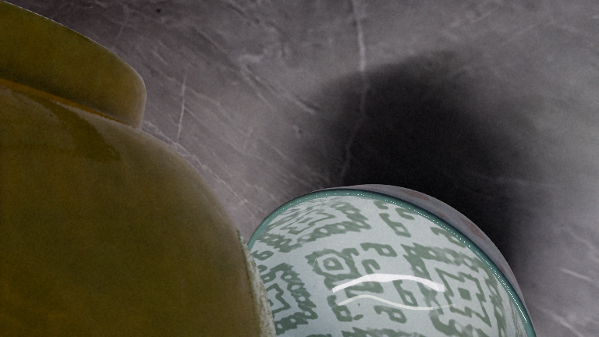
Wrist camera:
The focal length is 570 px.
What's the distance from my viewpoint to the point at (174, 22), in cm? Tell me briefly.
Answer:
27.7 centimetres from the camera.
whether the point at (144, 15) is farther from the viewer than the point at (431, 172)
(yes/no)
Answer:
yes
What's the camera depth reading for the point at (427, 122), in cm? Tell me briefly.
Answer:
I'd say 23.4 centimetres.
Is the point at (271, 257) less than 10 centimetres away from where the picture was taken? (yes/no)
Answer:
no
How far into the scene is the point at (338, 235), counting from the camera, in cm? Tell me briefly.
Answer:
About 25.1 centimetres from the camera.
Judging from the image, how far is the point at (338, 235) from the point at (431, 172), in cm? Tell me briefly.
Answer:
~4.9 centimetres
What's the spatial distance between the point at (174, 22) and the point at (271, 257), in cm? Tell me briefly.
Answer:
Around 12.6 centimetres.
From this vantage point, how far off is the point at (458, 148), in cm? Tell me briefly.
Answer:
Its depth is about 23.1 centimetres.
